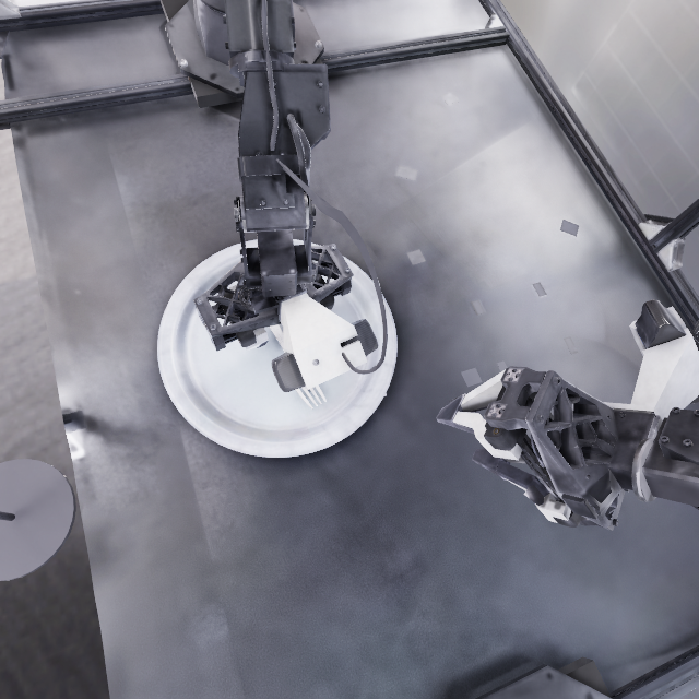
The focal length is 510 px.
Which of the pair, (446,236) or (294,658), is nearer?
(294,658)

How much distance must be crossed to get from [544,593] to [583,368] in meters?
0.261

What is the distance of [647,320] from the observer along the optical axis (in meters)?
0.352

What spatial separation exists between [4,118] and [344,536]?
0.666 meters

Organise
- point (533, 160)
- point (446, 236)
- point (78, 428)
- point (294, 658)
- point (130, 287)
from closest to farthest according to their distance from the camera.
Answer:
point (294, 658)
point (78, 428)
point (130, 287)
point (446, 236)
point (533, 160)

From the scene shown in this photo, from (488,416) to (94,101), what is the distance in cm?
65.5

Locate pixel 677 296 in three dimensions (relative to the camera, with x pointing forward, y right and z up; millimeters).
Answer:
(662, 428, 69)

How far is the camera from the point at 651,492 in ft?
1.046

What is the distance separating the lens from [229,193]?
0.654 m

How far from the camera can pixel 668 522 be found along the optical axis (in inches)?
21.83

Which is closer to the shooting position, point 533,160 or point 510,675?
point 510,675

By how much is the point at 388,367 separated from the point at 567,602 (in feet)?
0.978

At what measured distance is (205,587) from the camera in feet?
1.573

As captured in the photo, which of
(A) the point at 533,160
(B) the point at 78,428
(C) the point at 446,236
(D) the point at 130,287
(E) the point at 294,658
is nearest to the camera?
(E) the point at 294,658

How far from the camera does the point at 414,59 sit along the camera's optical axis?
78.9 centimetres

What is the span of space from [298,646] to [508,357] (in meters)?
0.382

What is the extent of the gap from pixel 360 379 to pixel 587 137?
1.658ft

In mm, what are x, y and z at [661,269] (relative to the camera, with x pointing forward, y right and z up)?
(675, 415, 107)

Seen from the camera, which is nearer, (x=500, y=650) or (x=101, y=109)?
(x=500, y=650)

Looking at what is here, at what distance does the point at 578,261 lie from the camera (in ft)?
2.218

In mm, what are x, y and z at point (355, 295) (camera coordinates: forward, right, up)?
(610, 7, 65)

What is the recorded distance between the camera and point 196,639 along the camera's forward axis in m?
0.463

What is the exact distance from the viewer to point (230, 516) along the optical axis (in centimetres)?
50.6
